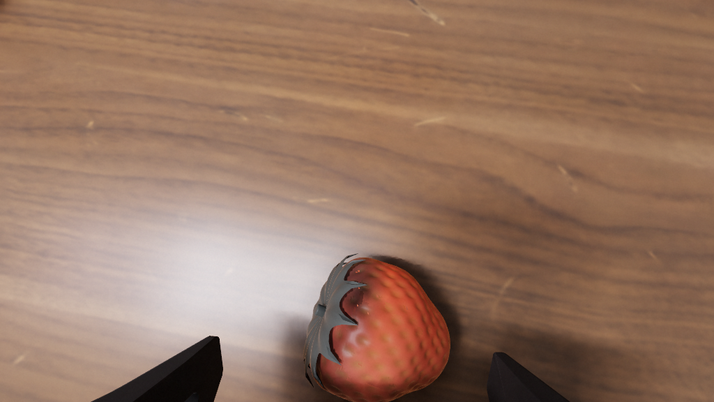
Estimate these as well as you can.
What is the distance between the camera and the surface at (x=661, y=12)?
Approximately 16.2cm
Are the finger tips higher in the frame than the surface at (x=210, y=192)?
No
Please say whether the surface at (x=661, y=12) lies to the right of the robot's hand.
Yes
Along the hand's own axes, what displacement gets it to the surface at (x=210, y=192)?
6.5cm to the left, 3.1cm up and 5.9cm forward
